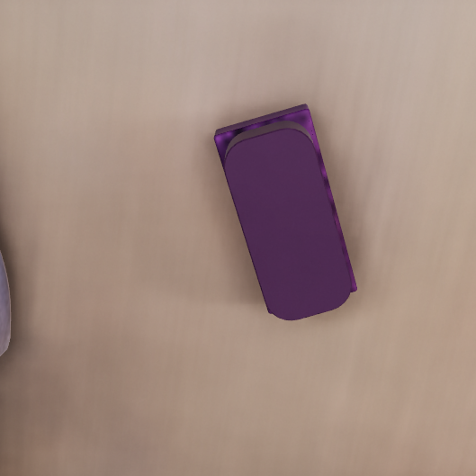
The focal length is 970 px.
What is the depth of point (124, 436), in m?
0.359
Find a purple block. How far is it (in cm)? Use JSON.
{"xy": [311, 256], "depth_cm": 30.5}
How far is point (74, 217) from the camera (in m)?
0.328
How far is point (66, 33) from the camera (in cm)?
30.7
